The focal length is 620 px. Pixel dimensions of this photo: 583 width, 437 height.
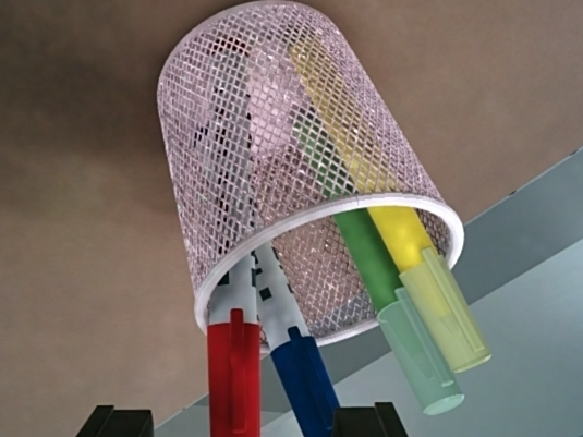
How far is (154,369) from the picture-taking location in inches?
17.27

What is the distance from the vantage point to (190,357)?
0.44m

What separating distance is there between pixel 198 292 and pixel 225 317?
0.046 feet

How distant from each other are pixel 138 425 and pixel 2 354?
0.25 m

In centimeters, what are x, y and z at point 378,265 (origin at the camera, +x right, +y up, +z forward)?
(3.1, -1.7, 22.3)

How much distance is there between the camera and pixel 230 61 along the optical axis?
21.9 centimetres

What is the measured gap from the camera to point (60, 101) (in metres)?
0.23

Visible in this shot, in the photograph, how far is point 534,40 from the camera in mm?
283

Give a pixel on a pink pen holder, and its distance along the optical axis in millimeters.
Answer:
[267, 107], 262 millimeters

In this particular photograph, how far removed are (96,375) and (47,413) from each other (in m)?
0.07

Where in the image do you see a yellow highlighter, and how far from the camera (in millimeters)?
(436, 300), 203 millimeters

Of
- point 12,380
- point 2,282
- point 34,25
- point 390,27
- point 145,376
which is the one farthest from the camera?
point 145,376

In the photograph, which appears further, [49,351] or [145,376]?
[145,376]

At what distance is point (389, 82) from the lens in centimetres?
27.6

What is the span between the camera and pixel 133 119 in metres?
0.25

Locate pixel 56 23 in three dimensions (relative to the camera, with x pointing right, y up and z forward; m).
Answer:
(-0.079, 0.065, 0.204)

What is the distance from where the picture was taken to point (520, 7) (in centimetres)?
26.4

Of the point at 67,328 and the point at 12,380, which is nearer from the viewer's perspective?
the point at 67,328

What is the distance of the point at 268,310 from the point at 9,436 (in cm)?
34.5
